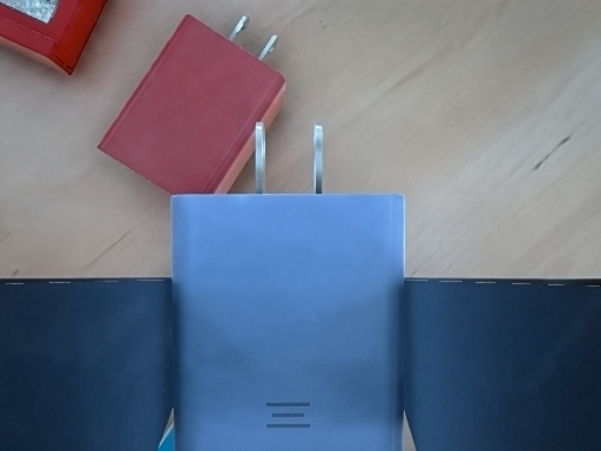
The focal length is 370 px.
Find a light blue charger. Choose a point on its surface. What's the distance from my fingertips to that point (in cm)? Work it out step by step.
Where the fingertips would meet: pixel (285, 294), depth: about 8.9 cm
Light blue charger: pixel (278, 312), depth: about 6.8 cm
Forward = object depth - fingertip depth = 6.8 - 8.9 = -2.1 cm
Right of the fingertips: about 0.0 cm
Down from the fingertips: about -0.1 cm
Straight-line distance = sqrt(forward^2 + right^2 + down^2) = sqrt((-2.1)^2 + 0.0^2 + (-0.1)^2) = 2.1 cm
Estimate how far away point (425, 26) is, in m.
0.159
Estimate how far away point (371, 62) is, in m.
0.157
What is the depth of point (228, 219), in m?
0.067
